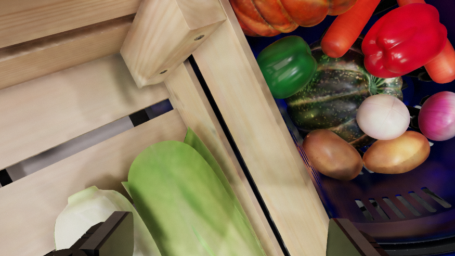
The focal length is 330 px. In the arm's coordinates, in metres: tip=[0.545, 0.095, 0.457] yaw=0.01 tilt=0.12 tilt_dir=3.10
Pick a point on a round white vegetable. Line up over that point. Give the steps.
Round white vegetable: at (377, 113)
Going straight down, the gripper lands at: (262, 123)
Offset right in the image ~ 0.146 m
Offset up in the image ~ 0.042 m
Image right, in the arm's axes = (cos(yaw), sin(yaw)) = (cos(0.01), sin(0.01)) = (1.000, 0.010)
Image up, in the arm's axes = (-sin(yaw), cos(yaw)) = (-0.010, 1.000)
Move = offset right * image right + offset up * image up = 0.146 * (1.000, 0.010) + 0.042 * (-0.010, 1.000) = (0.146, 0.043) m
New position = tip + move = (0.545, 0.095) + (0.146, 0.043) = (0.691, 0.138) m
Length of the move = sqrt(0.146**2 + 0.043**2) = 0.152 m
Lined up to begin with (within 0.02 m)? 0.152 >= 0.02, so no
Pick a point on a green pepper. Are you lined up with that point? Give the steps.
Green pepper: at (290, 63)
Going straight down, the gripper lands at: (262, 123)
Offset right in the image ~ 0.036 m
Offset up in the image ~ 0.098 m
Image right, in the arm's axes = (cos(yaw), sin(yaw)) = (cos(0.01), sin(0.01)) = (1.000, 0.010)
Image up, in the arm's axes = (-sin(yaw), cos(yaw)) = (-0.010, 1.000)
Move = offset right * image right + offset up * image up = 0.036 * (1.000, 0.010) + 0.098 * (-0.010, 1.000) = (0.035, 0.098) m
New position = tip + move = (0.545, 0.095) + (0.035, 0.098) = (0.580, 0.193) m
Length of the move = sqrt(0.035**2 + 0.098**2) = 0.104 m
Lined up (within 0.02 m)? 0.104 >= 0.02, so no
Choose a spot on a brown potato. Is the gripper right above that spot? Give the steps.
Brown potato: at (400, 160)
Going straight down, the gripper lands at: (262, 123)
Offset right in the image ~ 0.182 m
Offset up in the image ~ -0.017 m
Image right, in the arm's axes = (cos(yaw), sin(yaw)) = (cos(0.01), sin(0.01)) = (1.000, 0.010)
Image up, in the arm's axes = (-sin(yaw), cos(yaw)) = (-0.010, 1.000)
Move = offset right * image right + offset up * image up = 0.182 * (1.000, 0.010) + (-0.017) * (-0.010, 1.000) = (0.182, -0.015) m
New position = tip + move = (0.545, 0.095) + (0.182, -0.015) = (0.727, 0.080) m
Length of the move = sqrt(0.182**2 + (-0.015)**2) = 0.183 m
Lined up (within 0.02 m)? 0.183 >= 0.02, so no
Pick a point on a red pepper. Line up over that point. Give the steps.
Red pepper: at (407, 27)
Going straight down, the gripper lands at: (262, 123)
Offset right in the image ~ 0.165 m
Offset up in the image ~ 0.140 m
Image right, in the arm's axes = (cos(yaw), sin(yaw)) = (cos(0.01), sin(0.01)) = (1.000, 0.010)
Image up, in the arm's axes = (-sin(yaw), cos(yaw)) = (-0.010, 1.000)
Move = offset right * image right + offset up * image up = 0.165 * (1.000, 0.010) + 0.140 * (-0.010, 1.000) = (0.164, 0.142) m
New position = tip + move = (0.545, 0.095) + (0.164, 0.142) = (0.709, 0.237) m
Length of the move = sqrt(0.164**2 + 0.142**2) = 0.217 m
Lined up to begin with (within 0.02 m)? 0.217 >= 0.02, so no
